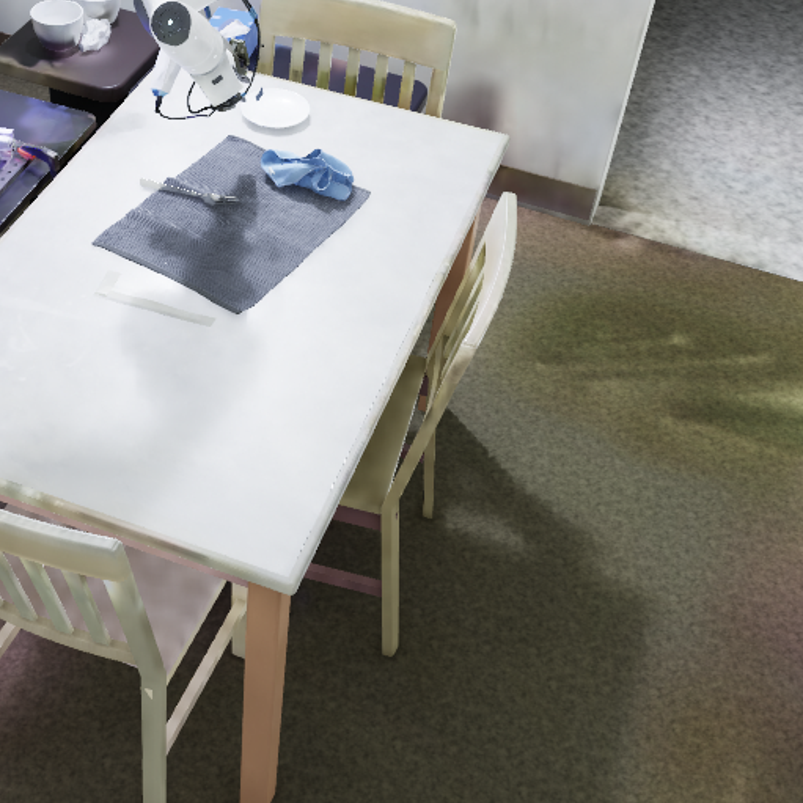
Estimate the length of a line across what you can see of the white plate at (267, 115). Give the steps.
Real span ~ 13.8 cm
Edge pixels: (240, 107), (309, 107)
Apparent span = 309 - 240 = 69 px
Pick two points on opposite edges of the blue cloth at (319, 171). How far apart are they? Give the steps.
Real span ~ 18.5 cm
Edge pixels: (260, 159), (354, 179)
Apparent span = sqrt((354 - 260)**2 + (179 - 159)**2) = 96 px
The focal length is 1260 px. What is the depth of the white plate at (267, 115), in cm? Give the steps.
Depth = focal length * real span / apparent span = 1260 * 13.8 / 69 = 252.0 cm
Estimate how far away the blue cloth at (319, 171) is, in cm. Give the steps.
Depth = focal length * real span / apparent span = 1260 * 18.5 / 96 = 242.8 cm
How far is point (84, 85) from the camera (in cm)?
316.0
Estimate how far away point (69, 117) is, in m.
2.546
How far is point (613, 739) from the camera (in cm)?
243.5
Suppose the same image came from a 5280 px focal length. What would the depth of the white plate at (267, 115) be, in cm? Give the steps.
Depth = focal length * real span / apparent span = 5280 * 13.8 / 69 = 1056.0 cm
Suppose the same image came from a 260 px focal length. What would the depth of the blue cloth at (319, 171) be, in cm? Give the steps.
Depth = focal length * real span / apparent span = 260 * 18.5 / 96 = 50.1 cm
